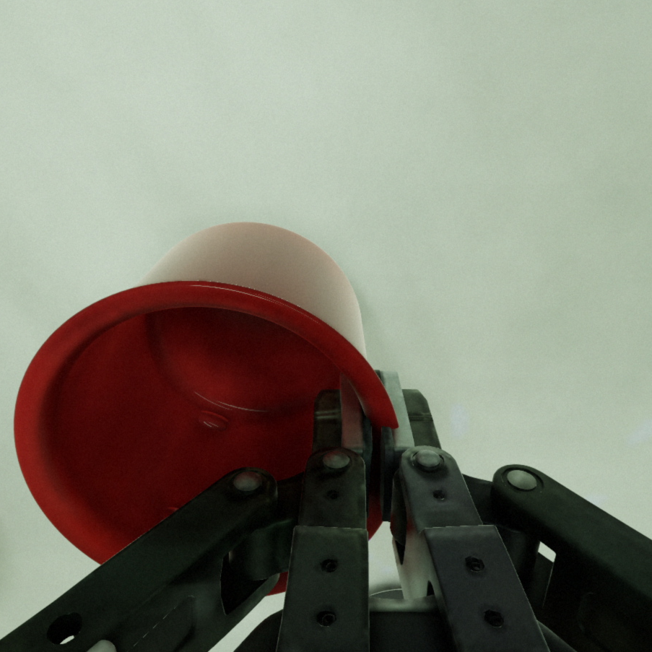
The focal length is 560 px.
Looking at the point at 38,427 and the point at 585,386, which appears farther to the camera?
the point at 585,386

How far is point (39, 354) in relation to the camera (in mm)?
122

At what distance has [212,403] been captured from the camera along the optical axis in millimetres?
218

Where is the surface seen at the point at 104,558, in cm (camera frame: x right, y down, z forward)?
(-5.8, 6.1, 14.6)

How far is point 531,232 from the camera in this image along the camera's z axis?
0.789 ft

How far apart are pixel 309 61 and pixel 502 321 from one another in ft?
0.456

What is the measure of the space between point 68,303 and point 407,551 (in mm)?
203

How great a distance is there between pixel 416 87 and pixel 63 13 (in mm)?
135

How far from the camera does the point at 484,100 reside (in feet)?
0.719

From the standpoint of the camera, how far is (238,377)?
21.5 cm

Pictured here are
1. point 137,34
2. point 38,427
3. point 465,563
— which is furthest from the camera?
point 137,34

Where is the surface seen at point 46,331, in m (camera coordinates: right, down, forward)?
(-0.129, 0.002, 0.258)

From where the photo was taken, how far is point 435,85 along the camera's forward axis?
21.7 centimetres

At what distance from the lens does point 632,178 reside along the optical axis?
232 mm

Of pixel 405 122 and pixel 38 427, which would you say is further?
pixel 405 122

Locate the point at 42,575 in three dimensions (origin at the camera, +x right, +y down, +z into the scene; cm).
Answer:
(-16.3, 14.4, 32.0)

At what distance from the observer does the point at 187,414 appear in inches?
8.15

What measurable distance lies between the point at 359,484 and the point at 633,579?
0.048 metres

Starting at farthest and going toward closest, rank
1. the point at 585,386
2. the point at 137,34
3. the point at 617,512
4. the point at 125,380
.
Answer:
the point at 617,512 → the point at 585,386 → the point at 137,34 → the point at 125,380

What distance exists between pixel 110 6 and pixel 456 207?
0.153 meters

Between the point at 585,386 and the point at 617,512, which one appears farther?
the point at 617,512

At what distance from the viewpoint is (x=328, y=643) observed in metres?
0.075

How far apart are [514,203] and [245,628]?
0.287 meters
